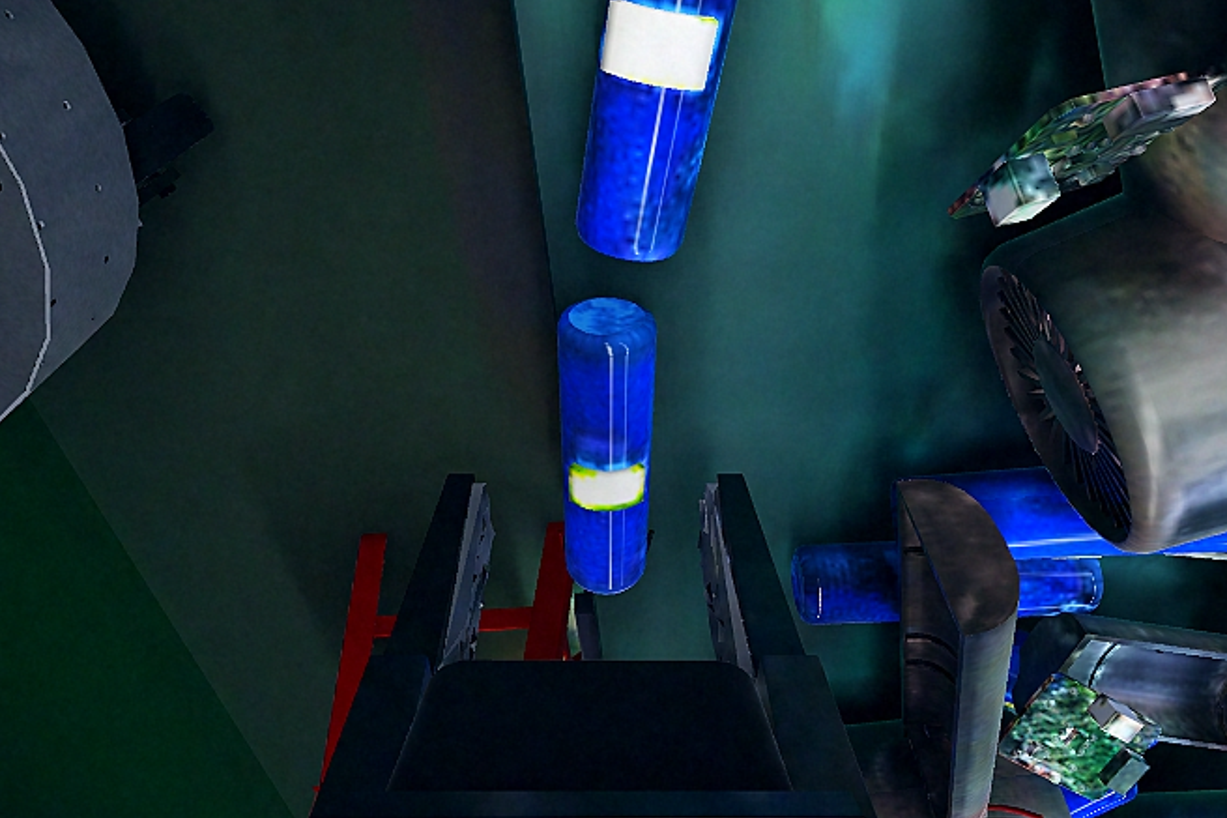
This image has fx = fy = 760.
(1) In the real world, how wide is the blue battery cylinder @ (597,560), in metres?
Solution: 0.017 metres
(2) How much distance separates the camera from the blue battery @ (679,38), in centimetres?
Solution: 9.7 centimetres
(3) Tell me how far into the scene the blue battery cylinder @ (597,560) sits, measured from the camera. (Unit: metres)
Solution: 0.155 metres
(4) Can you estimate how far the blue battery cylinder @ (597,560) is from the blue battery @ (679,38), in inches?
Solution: 3.9 inches
